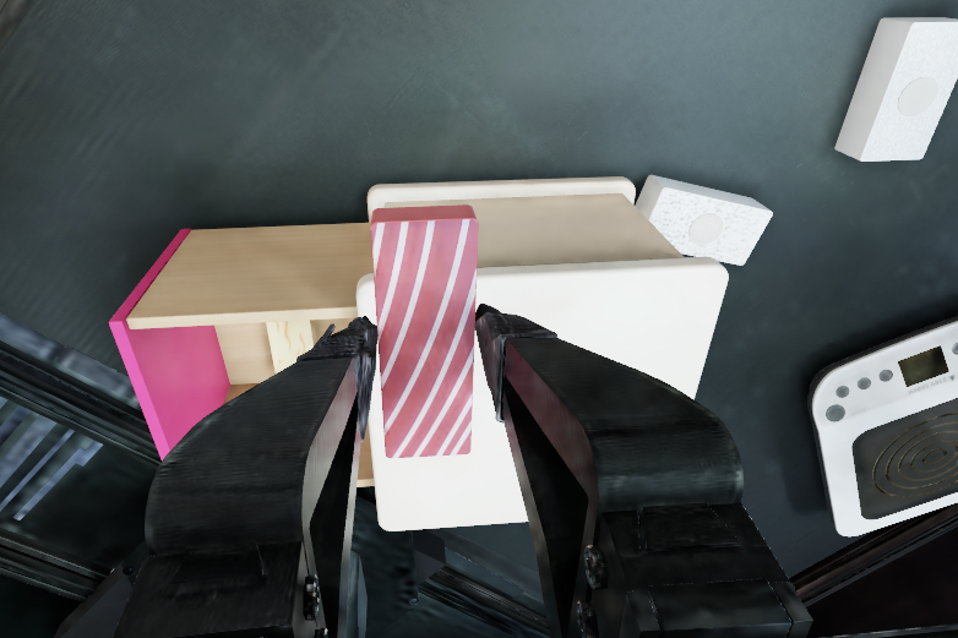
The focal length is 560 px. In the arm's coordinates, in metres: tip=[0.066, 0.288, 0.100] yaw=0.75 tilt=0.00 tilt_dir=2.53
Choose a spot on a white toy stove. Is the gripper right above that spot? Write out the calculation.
White toy stove: at (950, 401)
Spot straight below the gripper: (409, 139)
Error right in the picture ≈ 0.367 m
Error up in the picture ≈ -0.182 m
Picture right, in the arm's axes = (cos(yaw), sin(yaw)) = (cos(0.75), sin(0.75)) = (0.732, 0.682)
Picture up, in the arm's axes = (-sin(yaw), cos(yaw)) = (-0.682, 0.732)
Move = error right × picture right + error up × picture up = 0.367 × (0.732, 0.682) + (-0.182) × (-0.682, 0.732) = (0.393, 0.117) m
New position = tip + move = (0.066, 0.288) + (0.393, 0.117) = (0.459, 0.405) m
Distance to move = √(0.393² + 0.117²) = 0.410 m
Lined up (within 0.02 m)? 0.410 ≥ 0.02, so no
